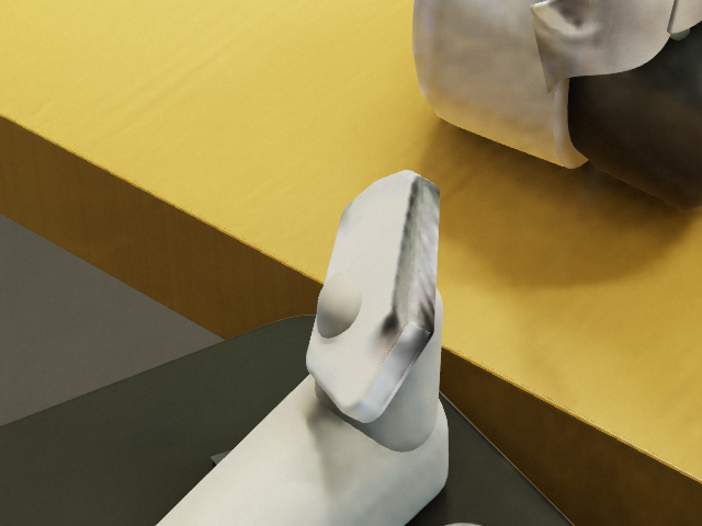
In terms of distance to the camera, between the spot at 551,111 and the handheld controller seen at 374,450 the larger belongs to the spot at 551,111.
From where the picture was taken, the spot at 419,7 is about 0.602 meters away.
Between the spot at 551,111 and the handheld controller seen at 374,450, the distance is 0.133 meters.
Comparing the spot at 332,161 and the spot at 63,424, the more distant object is the spot at 332,161.
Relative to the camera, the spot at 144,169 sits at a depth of 0.637 meters.
